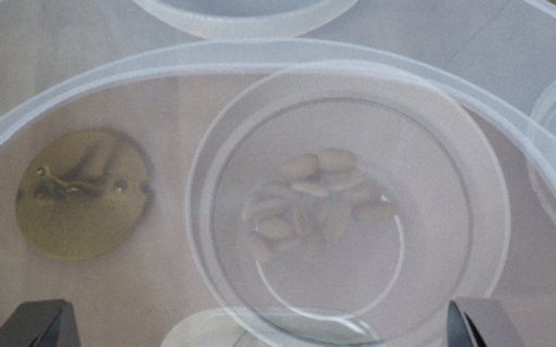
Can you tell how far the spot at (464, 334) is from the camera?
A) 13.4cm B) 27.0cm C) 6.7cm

C) 6.7cm

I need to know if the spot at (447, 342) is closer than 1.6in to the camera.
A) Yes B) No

B) No

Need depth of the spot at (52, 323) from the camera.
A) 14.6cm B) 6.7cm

B) 6.7cm

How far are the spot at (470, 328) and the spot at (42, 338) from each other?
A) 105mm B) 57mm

B) 57mm

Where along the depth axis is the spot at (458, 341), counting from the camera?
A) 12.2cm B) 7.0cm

B) 7.0cm

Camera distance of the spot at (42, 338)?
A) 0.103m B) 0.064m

B) 0.064m

